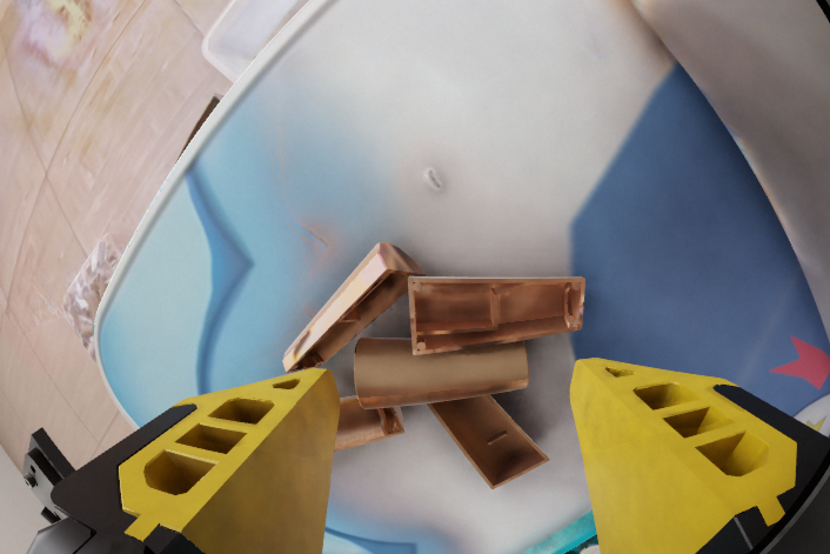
Say whether the arm needs to shift left or right to align with the casing at pixel <484, 429>.
Right
How far in front of the end effector tip, along its axis, is the spot at pixel <359, 67> (millimeters)?
About 46 millimetres
Up or down, in the image from the gripper's camera, to point the fingers at the casing at pixel <484, 429>?
Down
which direction should the robot hand go, and how much, to face the spot at pixel <486, 299> straight on
Answer in millimeters.
Right 9 millimetres, then up 10 millimetres
Teleop check — nudging the hand 60 millimetres forward, would it still be short of the spot at pixel <402, 248>? Reply YES or NO.
NO
Where do I need to move, side to side and up and down, to be pointing at the spot at pixel <359, 67> (millimeters)?
Left 26 millimetres, then up 73 millimetres
Looking at the gripper, is the spot at pixel <402, 248> off to its left or its right?
Left
how far in front of the tool tip is the casing at pixel <484, 429>, along the approach
Answer in millimeters.
About 11 millimetres
